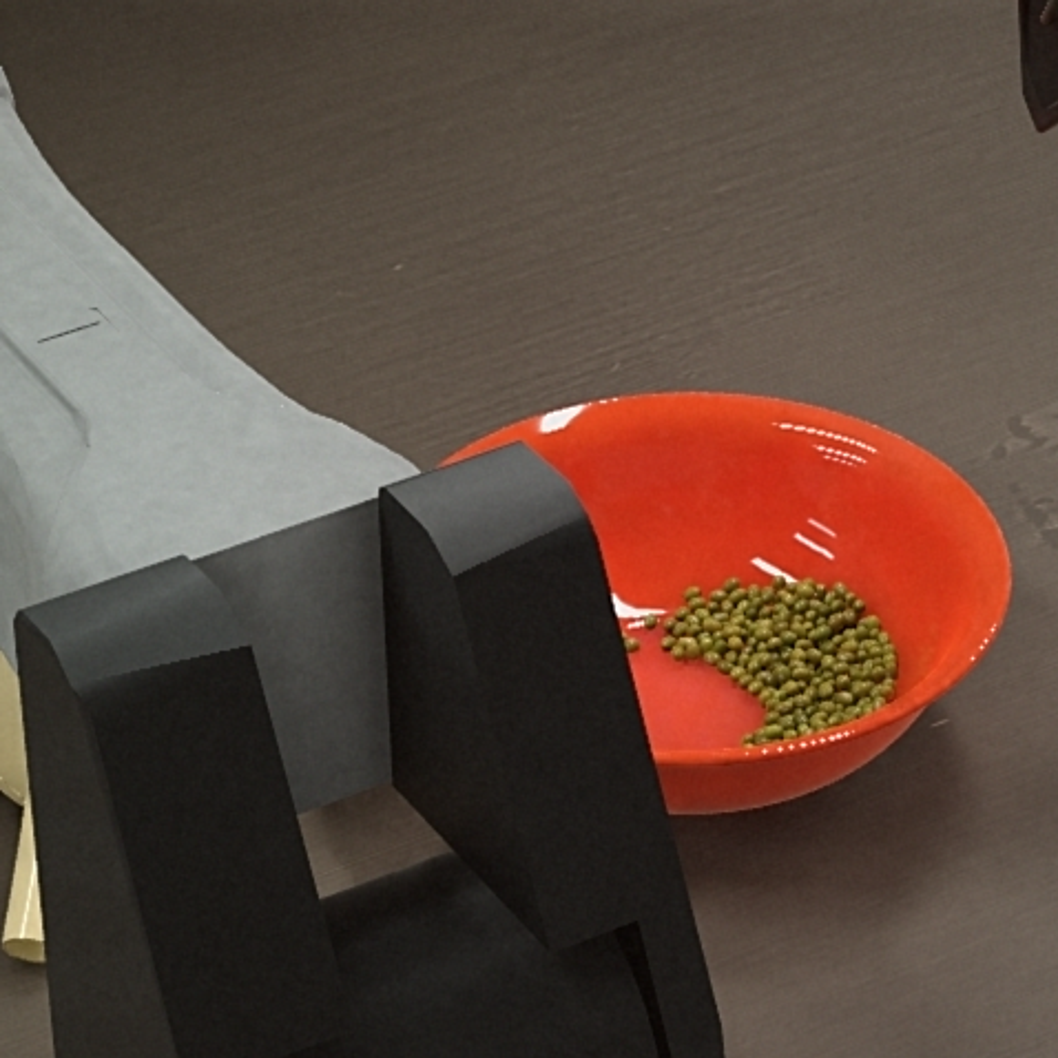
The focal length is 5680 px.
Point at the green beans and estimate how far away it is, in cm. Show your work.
Position in the image: (875, 642)
Opposite edges: (817, 672), (894, 644)
Size in pixels = sqrt((894 - 817)^2 + (672 - 644)^2) = 82 px
True size: about 2.3 cm
Distance from the camera = focal length * true size / size in pixels = 5680 * 2.3 / 82 = 159.3 cm
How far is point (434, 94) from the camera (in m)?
1.875
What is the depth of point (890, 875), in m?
1.533
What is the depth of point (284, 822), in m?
0.868
